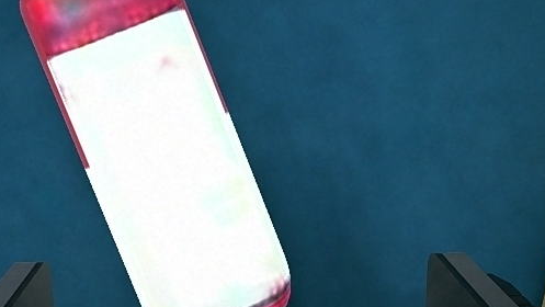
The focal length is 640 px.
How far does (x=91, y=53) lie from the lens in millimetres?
219

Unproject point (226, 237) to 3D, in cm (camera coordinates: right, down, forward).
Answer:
(-1.7, 3.0, 22.9)

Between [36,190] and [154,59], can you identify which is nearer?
[154,59]

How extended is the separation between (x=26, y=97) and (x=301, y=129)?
123 millimetres

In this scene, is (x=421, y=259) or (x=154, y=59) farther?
(x=421, y=259)

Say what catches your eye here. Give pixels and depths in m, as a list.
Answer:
- bottle [139,137]: 0.222 m

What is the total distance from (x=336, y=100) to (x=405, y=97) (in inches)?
1.18

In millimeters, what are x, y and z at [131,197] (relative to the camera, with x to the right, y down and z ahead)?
(-50, 16, 224)

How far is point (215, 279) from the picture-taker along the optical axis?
229 mm

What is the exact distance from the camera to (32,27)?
8.69 inches

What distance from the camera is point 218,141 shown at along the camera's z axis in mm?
229

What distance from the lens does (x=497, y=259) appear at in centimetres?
29.2

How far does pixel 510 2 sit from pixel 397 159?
0.270ft

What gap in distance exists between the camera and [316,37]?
0.924 ft

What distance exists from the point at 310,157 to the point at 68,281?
123 mm

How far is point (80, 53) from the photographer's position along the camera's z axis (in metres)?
0.218

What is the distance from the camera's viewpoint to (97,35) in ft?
0.717
